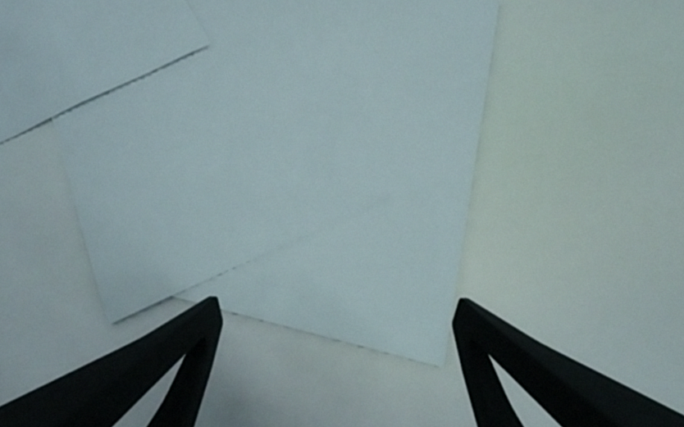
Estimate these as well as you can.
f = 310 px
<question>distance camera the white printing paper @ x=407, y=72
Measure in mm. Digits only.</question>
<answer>251</answer>
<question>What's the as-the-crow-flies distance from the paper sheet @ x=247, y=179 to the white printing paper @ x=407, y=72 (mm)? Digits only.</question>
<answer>149</answer>
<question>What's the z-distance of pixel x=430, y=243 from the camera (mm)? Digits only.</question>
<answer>204</answer>
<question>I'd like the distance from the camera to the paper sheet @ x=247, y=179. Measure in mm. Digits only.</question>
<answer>218</answer>
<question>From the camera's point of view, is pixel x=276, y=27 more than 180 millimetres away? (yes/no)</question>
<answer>yes</answer>
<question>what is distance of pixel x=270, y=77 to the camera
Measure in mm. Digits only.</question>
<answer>247</answer>
